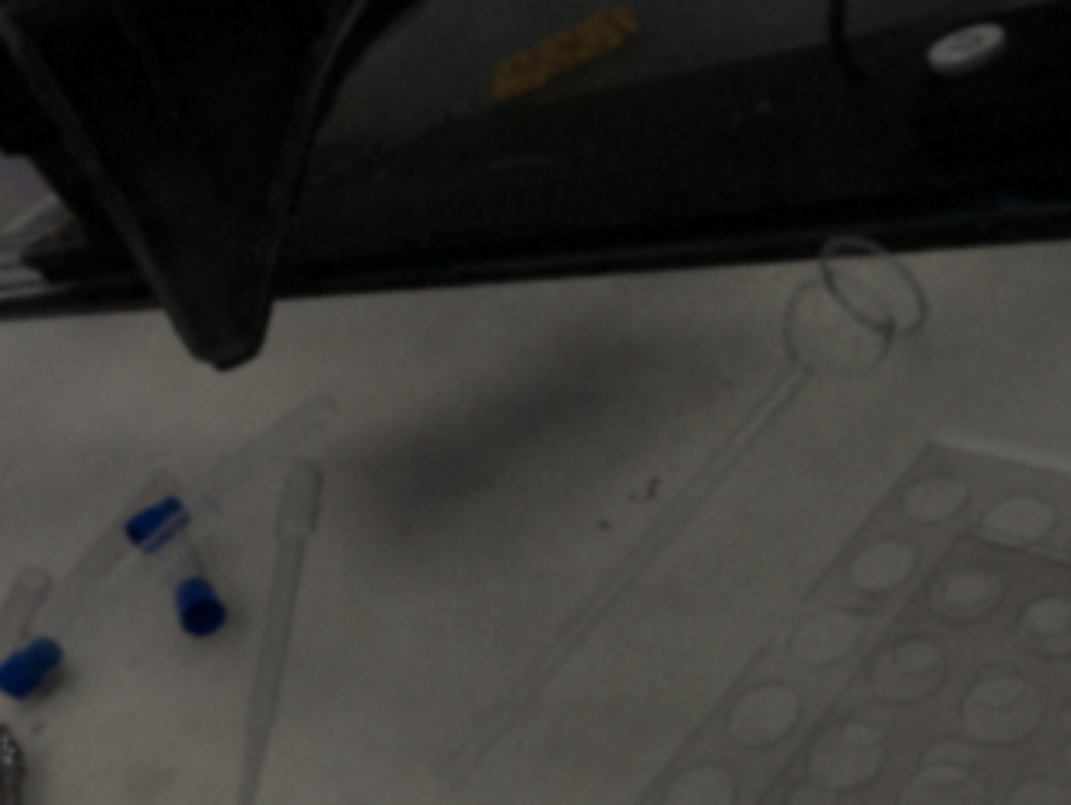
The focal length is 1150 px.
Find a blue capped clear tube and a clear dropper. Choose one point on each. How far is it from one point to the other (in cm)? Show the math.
Blue capped clear tube: pixel (71, 621), depth: about 35.5 cm
Clear dropper: pixel (281, 596), depth: about 33.4 cm
Difference in the image plane: about 7.3 cm
Depth difference = 35.5 - 33.4 = 2.1 cm
Total distance = sqrt(difference in the image plane^2 + depth difference^2) = sqrt(7.3^2 + 2.1^2) = 7.6 cm
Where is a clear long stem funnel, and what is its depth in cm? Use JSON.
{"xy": [841, 302], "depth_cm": 29.8}
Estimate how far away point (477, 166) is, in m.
0.573
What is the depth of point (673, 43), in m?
0.602
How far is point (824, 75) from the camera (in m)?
0.486
